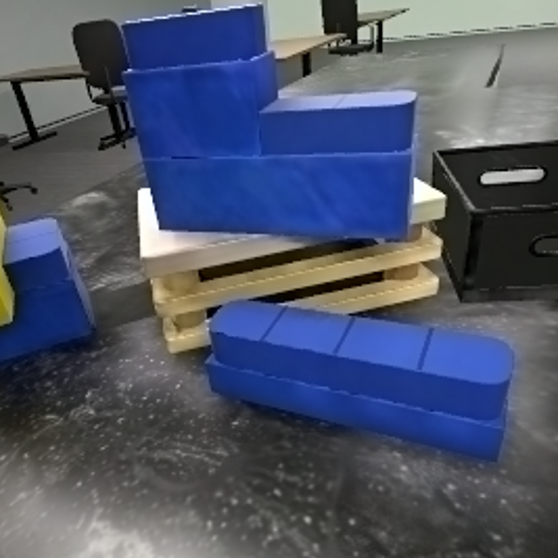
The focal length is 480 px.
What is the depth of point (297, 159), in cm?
20.9
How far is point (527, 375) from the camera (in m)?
0.218
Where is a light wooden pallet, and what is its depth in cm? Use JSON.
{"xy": [203, 249], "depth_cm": 23.5}
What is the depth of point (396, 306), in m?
0.277
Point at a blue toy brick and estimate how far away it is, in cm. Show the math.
Position in the image: (329, 178)
Opposite edges: (144, 165), (415, 165)
Apparent size = 415 - 144 = 271 px
Real size: about 12.6 cm
Distance from the camera = focal length * real size / apparent size = 480 * 12.6 / 271 = 22.3 cm
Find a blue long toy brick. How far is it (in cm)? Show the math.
Position in the image: (329, 383)
Opposite edges: (209, 328), (507, 403)
Apparent size = sqrt((507 - 209)^2 + (403 - 328)^2) = 307 px
Real size: about 12.0 cm
Distance from the camera = focal length * real size / apparent size = 480 * 12.0 / 307 = 18.8 cm
